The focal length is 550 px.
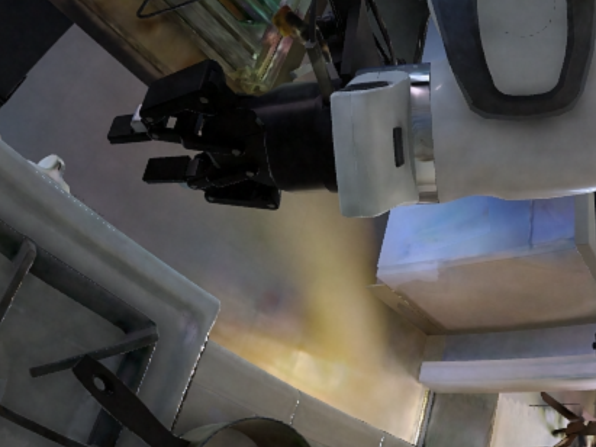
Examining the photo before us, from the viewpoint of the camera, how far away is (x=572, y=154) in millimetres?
269

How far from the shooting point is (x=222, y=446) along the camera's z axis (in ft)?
1.469

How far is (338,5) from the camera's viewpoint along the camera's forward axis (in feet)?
1.064

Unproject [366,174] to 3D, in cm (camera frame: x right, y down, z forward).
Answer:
(3.3, -2.3, 26.1)

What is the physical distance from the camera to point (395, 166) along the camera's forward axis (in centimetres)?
28.0

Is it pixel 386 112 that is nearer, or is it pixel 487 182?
pixel 386 112

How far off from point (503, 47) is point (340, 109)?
0.085 meters

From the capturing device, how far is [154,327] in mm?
418

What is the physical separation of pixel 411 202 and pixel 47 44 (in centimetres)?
51.3

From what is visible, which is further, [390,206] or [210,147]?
[210,147]

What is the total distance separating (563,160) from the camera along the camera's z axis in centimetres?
27.3

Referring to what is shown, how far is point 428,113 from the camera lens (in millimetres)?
288

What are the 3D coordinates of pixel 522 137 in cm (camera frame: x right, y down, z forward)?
(12.0, -4.4, 27.3)

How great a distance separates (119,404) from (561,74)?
32.9 cm

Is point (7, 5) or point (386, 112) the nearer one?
point (386, 112)

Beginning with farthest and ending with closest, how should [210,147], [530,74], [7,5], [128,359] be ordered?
1. [7,5]
2. [128,359]
3. [210,147]
4. [530,74]

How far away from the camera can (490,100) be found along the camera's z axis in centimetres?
25.6

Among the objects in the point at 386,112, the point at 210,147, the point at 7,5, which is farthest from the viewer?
the point at 7,5

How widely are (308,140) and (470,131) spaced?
0.094m

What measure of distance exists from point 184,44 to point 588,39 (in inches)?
17.28

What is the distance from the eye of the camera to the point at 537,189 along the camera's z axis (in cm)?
29.2

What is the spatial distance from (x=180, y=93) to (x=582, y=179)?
24.0cm

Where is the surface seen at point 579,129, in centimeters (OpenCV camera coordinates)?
(15.1, -4.7, 26.3)
